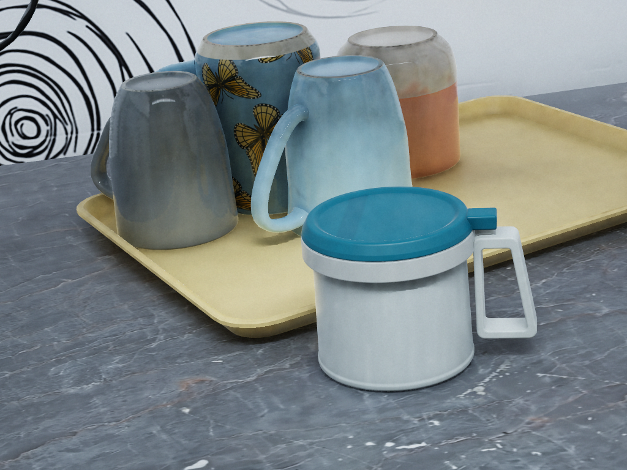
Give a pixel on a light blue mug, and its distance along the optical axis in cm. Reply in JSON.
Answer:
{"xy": [322, 130], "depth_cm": 81.2}

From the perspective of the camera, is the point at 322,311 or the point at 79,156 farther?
the point at 79,156

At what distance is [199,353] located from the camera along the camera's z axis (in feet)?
2.33

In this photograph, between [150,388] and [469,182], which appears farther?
[469,182]

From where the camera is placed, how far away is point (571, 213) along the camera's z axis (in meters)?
0.84

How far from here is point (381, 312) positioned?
63.4 centimetres

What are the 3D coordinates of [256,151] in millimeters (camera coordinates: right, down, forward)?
(-38, -56, 872)

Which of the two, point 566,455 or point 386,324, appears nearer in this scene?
point 566,455

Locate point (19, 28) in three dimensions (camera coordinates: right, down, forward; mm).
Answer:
(-117, -82, 520)

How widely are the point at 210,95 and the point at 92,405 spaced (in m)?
0.28

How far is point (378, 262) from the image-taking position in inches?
24.43

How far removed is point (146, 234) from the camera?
844 mm

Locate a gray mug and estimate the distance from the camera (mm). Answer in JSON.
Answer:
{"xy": [148, 182], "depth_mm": 830}

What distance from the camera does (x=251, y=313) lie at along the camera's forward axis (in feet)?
2.44

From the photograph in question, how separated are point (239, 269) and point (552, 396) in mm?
243

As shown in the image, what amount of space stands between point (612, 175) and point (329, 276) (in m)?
0.34

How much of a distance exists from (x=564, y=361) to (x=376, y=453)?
4.90 inches

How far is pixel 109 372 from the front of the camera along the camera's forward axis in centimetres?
69.8

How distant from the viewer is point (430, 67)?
91.0cm
